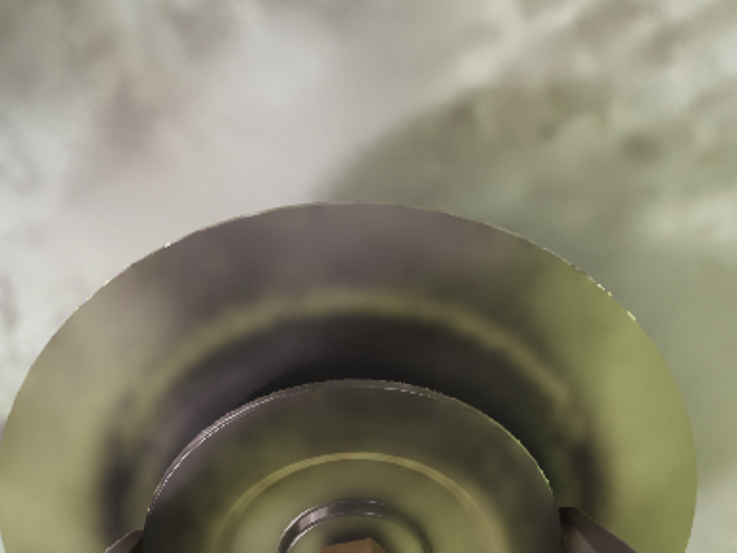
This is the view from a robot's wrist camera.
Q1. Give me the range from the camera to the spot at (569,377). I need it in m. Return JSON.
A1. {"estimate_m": 0.10}

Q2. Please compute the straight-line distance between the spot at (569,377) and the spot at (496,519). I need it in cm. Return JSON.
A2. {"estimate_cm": 2}

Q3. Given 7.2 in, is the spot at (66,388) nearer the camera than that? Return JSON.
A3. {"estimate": true}

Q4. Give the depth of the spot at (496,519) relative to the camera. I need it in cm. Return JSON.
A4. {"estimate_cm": 10}

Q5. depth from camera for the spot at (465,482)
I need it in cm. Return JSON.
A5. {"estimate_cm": 10}

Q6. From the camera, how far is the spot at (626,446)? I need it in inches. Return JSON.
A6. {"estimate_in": 4}

